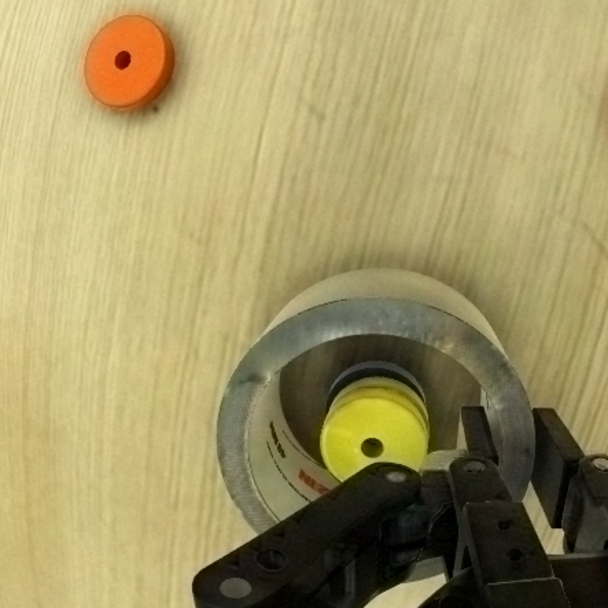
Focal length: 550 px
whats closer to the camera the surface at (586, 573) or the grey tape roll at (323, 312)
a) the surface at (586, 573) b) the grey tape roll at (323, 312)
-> a
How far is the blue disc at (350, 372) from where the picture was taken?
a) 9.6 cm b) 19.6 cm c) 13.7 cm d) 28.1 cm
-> b
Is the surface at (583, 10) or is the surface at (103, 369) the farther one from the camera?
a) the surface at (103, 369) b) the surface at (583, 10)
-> a
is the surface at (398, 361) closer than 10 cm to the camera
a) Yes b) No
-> b
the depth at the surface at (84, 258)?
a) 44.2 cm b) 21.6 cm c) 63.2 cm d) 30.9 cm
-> b
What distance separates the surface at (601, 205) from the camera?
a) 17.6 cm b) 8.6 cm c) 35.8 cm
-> a
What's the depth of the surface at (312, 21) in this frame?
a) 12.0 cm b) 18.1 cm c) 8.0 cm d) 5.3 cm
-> b
